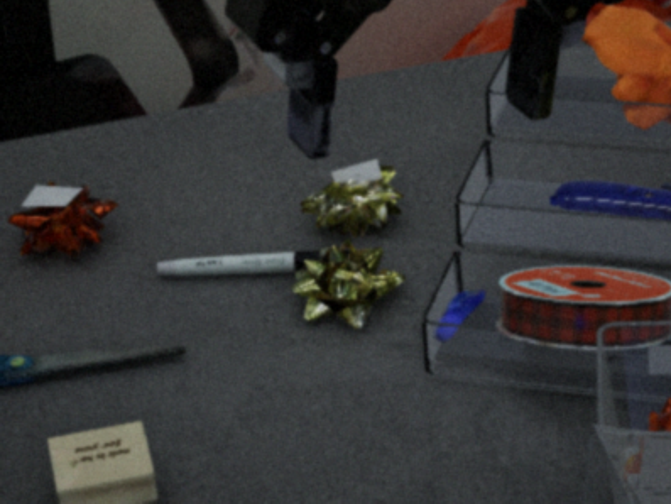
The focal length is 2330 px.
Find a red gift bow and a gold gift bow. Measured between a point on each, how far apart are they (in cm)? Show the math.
Red gift bow: at (56, 215), depth ≈ 144.7 cm
Gold gift bow: at (357, 288), depth ≈ 137.0 cm
Difference in the image plane ≈ 19.4 cm
Depth difference = 144.7 − 137.0 = 7.7 cm
Distance = √(difference in the image plane² + depth difference²) = √(19.4² + 7.7²) = 20.9 cm
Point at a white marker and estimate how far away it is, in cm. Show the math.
Location: (247, 268)
Opposite edges: (157, 268), (293, 261)
Size in the image = √((293 − 157)² + (268 − 261)²) = 136 px
True size ≈ 8.5 cm
Distance from the camera = focal length × true size / size in the image = 2330 × 8.5 / 136 = 145.6 cm
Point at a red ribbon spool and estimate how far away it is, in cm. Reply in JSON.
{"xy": [570, 291], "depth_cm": 127.4}
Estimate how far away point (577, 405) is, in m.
1.289
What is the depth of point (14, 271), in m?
1.453
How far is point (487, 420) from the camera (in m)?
1.282
